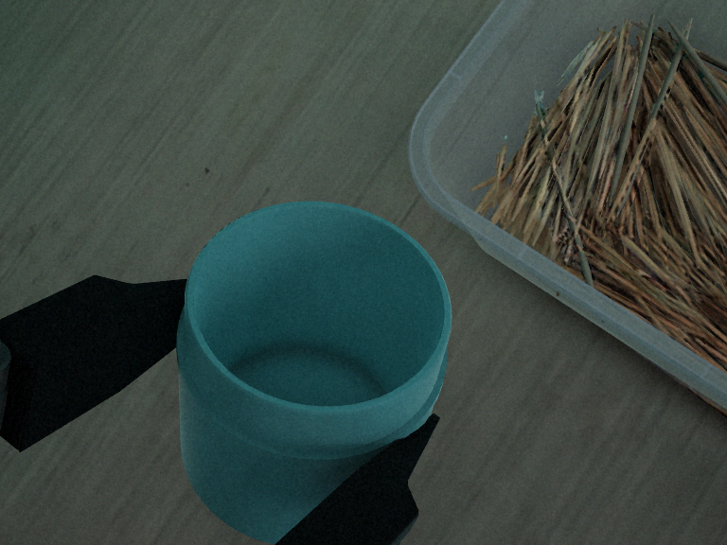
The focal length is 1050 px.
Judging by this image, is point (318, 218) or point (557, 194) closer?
point (318, 218)

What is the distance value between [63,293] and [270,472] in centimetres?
4.9

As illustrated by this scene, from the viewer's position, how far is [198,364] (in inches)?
7.29

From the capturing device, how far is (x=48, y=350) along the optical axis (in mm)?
175

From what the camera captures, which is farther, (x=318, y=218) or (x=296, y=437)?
(x=318, y=218)

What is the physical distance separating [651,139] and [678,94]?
0.058 ft

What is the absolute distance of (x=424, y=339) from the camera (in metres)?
0.210

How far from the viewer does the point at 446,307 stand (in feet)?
0.636

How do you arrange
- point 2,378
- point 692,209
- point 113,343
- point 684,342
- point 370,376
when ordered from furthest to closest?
point 692,209 → point 684,342 → point 370,376 → point 113,343 → point 2,378

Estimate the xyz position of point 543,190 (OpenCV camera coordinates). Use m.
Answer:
(0.052, -0.024, 0.301)

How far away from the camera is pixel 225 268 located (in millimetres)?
207

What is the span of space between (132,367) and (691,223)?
175 millimetres

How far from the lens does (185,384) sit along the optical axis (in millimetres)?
193

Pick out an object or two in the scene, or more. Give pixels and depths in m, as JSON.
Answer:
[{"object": "blue holder", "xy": [295, 405], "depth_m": 0.176}]

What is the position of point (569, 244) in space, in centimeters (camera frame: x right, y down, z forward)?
(5.8, -0.8, 29.7)

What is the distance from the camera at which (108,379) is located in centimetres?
19.5

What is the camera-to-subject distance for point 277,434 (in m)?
0.183

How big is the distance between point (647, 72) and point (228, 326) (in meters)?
0.162
